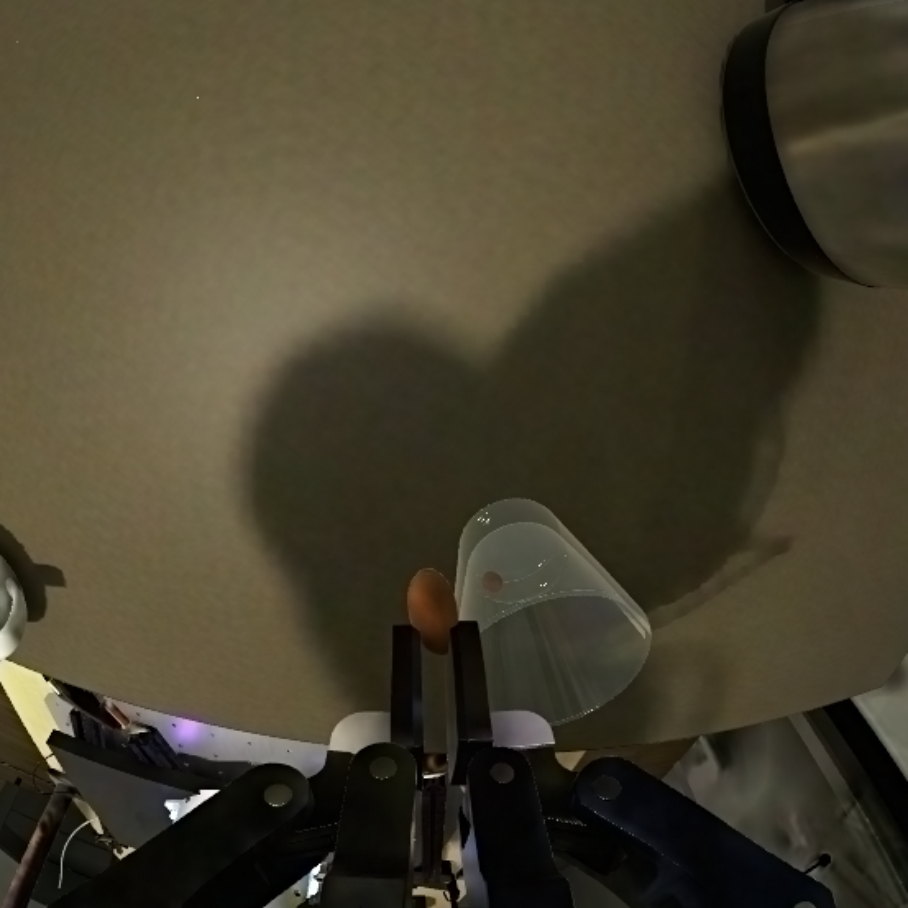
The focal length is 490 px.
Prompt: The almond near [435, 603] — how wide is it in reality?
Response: Somewhere near 0.011m.

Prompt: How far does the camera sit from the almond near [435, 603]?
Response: About 0.107m.

